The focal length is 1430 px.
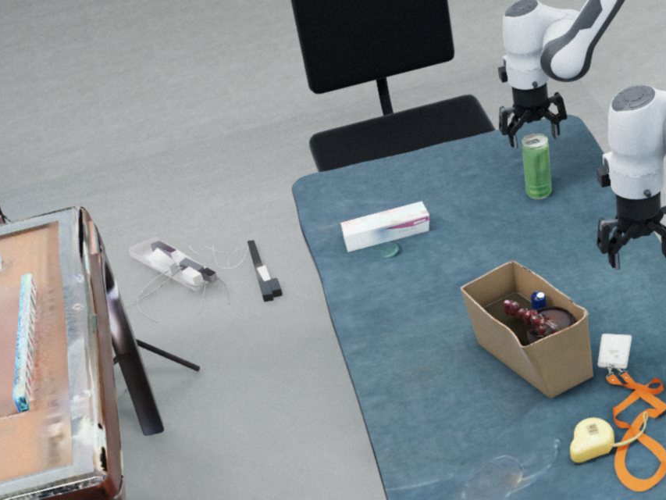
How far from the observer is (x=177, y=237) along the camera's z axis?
4668mm

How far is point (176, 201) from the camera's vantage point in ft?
15.880

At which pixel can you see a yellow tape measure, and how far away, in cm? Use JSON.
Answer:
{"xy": [586, 438], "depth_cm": 255.1}

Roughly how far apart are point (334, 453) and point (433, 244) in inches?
33.14

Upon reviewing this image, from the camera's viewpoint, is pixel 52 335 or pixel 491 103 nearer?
pixel 52 335

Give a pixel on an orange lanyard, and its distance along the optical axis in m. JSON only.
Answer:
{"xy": [654, 401], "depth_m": 2.640}

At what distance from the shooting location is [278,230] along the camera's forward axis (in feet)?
15.114

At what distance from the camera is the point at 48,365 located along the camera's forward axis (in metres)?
3.049

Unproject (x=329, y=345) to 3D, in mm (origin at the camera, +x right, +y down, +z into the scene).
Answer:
(-9, 275, 4102)

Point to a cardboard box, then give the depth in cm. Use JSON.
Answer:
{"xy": [554, 375], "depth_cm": 266.6}

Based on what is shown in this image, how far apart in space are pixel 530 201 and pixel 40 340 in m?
1.131

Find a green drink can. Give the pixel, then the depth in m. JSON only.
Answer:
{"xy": [537, 187], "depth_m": 3.190}

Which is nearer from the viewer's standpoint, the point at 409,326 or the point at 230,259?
the point at 409,326

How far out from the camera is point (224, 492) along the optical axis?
3702mm

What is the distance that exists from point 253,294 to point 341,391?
0.560 meters

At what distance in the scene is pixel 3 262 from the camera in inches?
133.51

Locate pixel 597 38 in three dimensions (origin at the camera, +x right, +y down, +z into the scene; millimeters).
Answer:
(528, -421, 2851)

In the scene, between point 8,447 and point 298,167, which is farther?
point 298,167

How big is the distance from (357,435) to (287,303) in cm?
63.6

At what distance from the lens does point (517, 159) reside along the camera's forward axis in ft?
11.006

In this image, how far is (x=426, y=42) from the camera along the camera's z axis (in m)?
4.084
